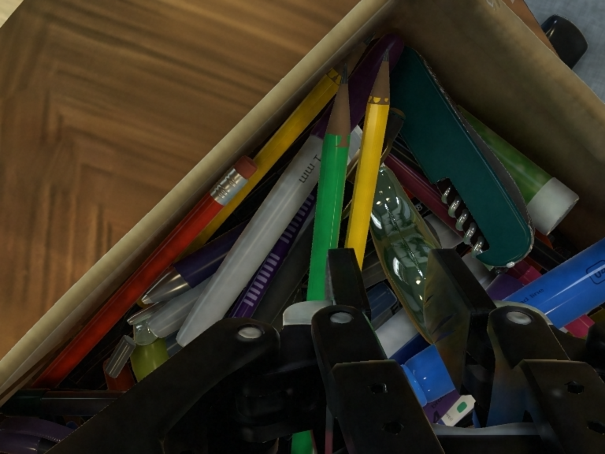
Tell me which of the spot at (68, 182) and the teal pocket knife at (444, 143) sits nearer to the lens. The teal pocket knife at (444, 143)
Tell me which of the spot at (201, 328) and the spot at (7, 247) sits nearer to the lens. The spot at (201, 328)
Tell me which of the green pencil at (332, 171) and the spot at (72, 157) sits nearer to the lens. The green pencil at (332, 171)
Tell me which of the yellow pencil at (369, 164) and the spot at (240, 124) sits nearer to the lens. The spot at (240, 124)
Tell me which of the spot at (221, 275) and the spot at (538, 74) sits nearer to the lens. The spot at (538, 74)
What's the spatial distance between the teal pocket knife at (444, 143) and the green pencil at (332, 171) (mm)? 49 millimetres
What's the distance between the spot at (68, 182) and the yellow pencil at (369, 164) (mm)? 146 millimetres
